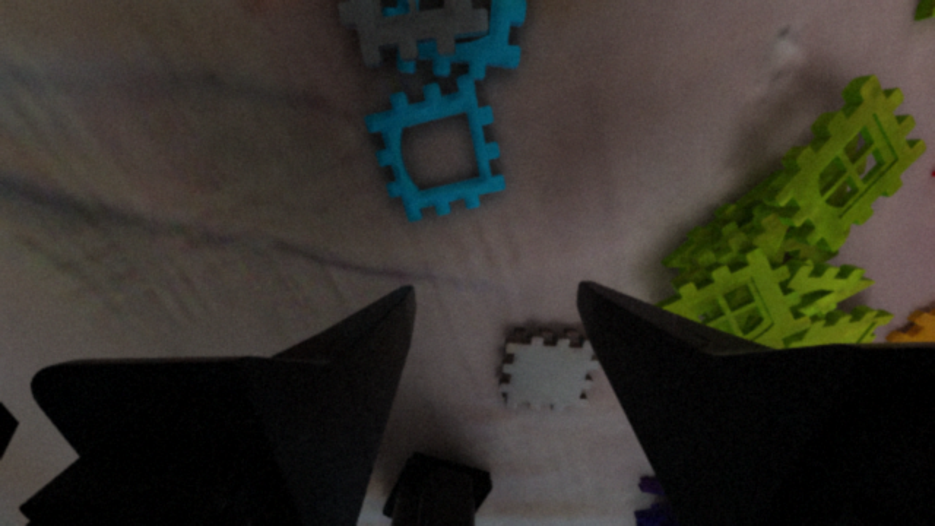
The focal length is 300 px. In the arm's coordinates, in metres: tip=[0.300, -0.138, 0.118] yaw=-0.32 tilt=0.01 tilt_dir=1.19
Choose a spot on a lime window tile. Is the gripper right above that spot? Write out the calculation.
Lime window tile: pixel (830, 140)
Spot straight below the gripper: (488, 253)
Gap right in the image ~ 0.124 m
Gap up in the image ~ 0.051 m
Image right, in the arm's axes = (cos(yaw), sin(yaw)) = (cos(-0.32), sin(-0.32)) = (0.949, -0.315)
Image up, in the arm's axes = (-sin(yaw), cos(yaw)) = (0.315, 0.949)
Move = gap right * image right + gap up * image up = 0.124 * (0.949, -0.315) + 0.051 * (0.315, 0.949) = (0.134, 0.009) m
New position = tip + move = (0.300, -0.138) + (0.134, 0.009) = (0.434, -0.129) m
Length of the move = sqrt(0.134**2 + 0.009**2) = 0.134 m
Lined up (within 0.02 m)? 0.134 >= 0.02, so no
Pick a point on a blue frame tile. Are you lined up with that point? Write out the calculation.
Blue frame tile: pixel (453, 104)
Spot straight below the gripper: (488, 253)
Gap right in the image ~ -0.015 m
Gap up in the image ~ 0.069 m
Image right, in the arm's axes = (cos(yaw), sin(yaw)) = (cos(-0.32), sin(-0.32)) = (0.949, -0.315)
Image up, in the arm's axes = (-sin(yaw), cos(yaw)) = (0.315, 0.949)
Move = gap right * image right + gap up * image up = -0.015 * (0.949, -0.315) + 0.069 * (0.315, 0.949) = (0.008, 0.070) m
New position = tip + move = (0.300, -0.138) + (0.008, 0.070) = (0.308, -0.068) m
Length of the move = sqrt(0.008**2 + 0.070**2) = 0.070 m
Lined up (within 0.02 m)? 0.070 >= 0.02, so no
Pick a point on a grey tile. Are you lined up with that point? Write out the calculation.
Grey tile: pixel (476, 24)
Spot straight below the gripper: (488, 253)
Gap right in the image ~ -0.005 m
Gap up in the image ~ 0.094 m
Image right, in the arm's axes = (cos(yaw), sin(yaw)) = (cos(-0.32), sin(-0.32)) = (0.949, -0.315)
Image up, in the arm's axes = (-sin(yaw), cos(yaw)) = (0.315, 0.949)
Move = gap right * image right + gap up * image up = -0.005 * (0.949, -0.315) + 0.094 * (0.315, 0.949) = (0.025, 0.091) m
New position = tip + move = (0.300, -0.138) + (0.025, 0.091) = (0.325, -0.047) m
Length of the move = sqrt(0.025**2 + 0.091**2) = 0.094 m
Lined up (within 0.02 m)? 0.094 >= 0.02, so no
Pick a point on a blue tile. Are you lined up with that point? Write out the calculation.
Blue tile: pixel (482, 57)
Spot straight below the gripper: (488, 253)
Gap right in the image ~ -0.003 m
Gap up in the image ~ 0.085 m
Image right, in the arm's axes = (cos(yaw), sin(yaw)) = (cos(-0.32), sin(-0.32)) = (0.949, -0.315)
Image up, in the arm's axes = (-sin(yaw), cos(yaw)) = (0.315, 0.949)
Move = gap right * image right + gap up * image up = -0.003 * (0.949, -0.315) + 0.085 * (0.315, 0.949) = (0.024, 0.082) m
New position = tip + move = (0.300, -0.138) + (0.024, 0.082) = (0.324, -0.056) m
Length of the move = sqrt(0.024**2 + 0.082**2) = 0.085 m
Lined up (within 0.02 m)? 0.085 >= 0.02, so no
